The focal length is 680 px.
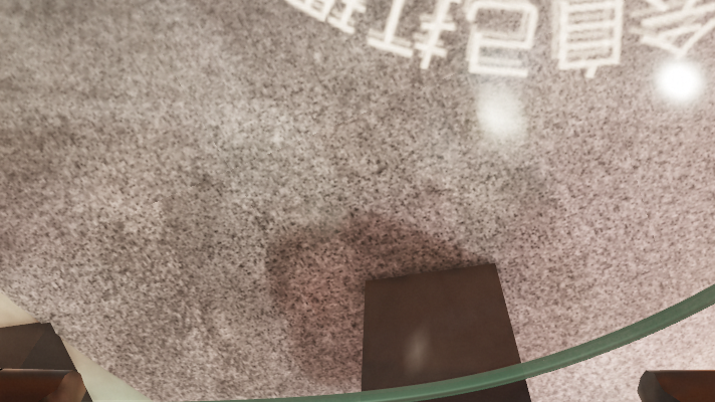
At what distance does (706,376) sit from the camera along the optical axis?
87mm

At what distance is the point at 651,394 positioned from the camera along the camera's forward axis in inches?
3.51

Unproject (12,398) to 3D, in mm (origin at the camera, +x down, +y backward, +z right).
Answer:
(25, -87, -43)

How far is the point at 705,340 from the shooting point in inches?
29.66

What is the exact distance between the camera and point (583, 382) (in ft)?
2.587

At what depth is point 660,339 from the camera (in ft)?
2.477

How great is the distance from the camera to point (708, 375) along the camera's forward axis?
0.087 metres

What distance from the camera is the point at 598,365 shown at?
2.545 feet

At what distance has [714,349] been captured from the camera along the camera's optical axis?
0.759 metres

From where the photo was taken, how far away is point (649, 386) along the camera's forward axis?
90 mm

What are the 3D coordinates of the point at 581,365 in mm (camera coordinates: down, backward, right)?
(191, -777, 261)

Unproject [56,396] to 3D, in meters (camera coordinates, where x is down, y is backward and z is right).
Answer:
(0.025, -0.089, -0.039)
